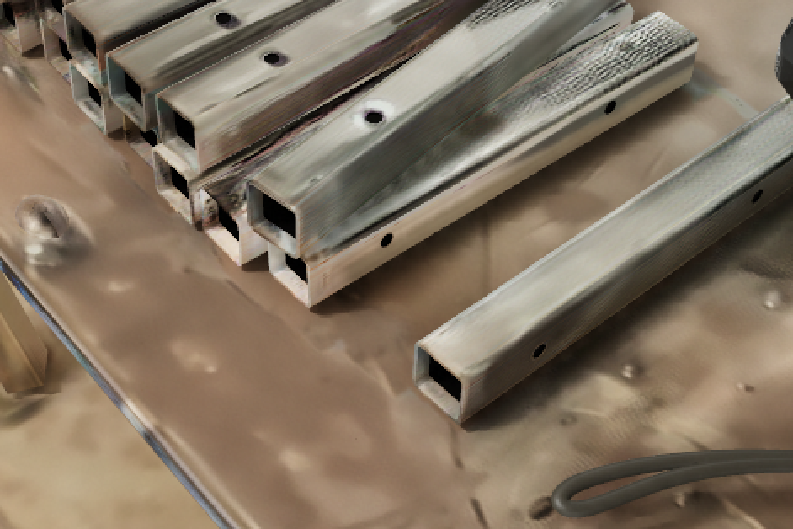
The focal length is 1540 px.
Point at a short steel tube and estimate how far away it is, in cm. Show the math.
Position in the image: (585, 280)
Endpoints: (591, 226), (640, 294)
Span in pixels = √((640 - 591)² + (294 - 226)²) = 84 px
Physical span ≈ 2.0 cm
Distance = focal length × physical span / span in pixels = 1540 × 2.0 / 84 = 36.7 cm
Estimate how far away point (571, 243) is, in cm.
34.5
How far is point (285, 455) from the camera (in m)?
0.32
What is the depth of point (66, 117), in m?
0.38
